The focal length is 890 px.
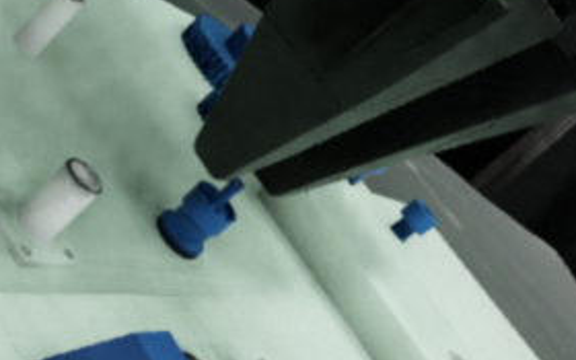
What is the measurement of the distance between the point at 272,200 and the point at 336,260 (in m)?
0.029

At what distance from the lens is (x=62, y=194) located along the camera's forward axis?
15.5 centimetres

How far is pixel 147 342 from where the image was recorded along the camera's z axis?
4.55 inches

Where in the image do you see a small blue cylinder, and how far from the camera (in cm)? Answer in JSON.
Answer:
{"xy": [202, 208], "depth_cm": 20.5}

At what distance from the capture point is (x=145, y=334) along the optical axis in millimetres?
117

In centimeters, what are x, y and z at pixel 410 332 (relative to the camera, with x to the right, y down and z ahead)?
(3.5, 4.4, 26.7)

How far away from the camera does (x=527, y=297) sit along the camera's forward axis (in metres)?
0.643

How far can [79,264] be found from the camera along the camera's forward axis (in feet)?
0.542

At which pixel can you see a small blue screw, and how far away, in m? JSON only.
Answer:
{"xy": [420, 214], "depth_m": 0.338}

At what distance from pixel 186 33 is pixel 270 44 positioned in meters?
0.178

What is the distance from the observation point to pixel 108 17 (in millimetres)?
295

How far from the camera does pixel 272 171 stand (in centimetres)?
21.7

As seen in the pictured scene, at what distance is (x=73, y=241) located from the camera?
17.3 cm

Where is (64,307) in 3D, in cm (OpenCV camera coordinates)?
(-3.5, 2.0, 13.8)
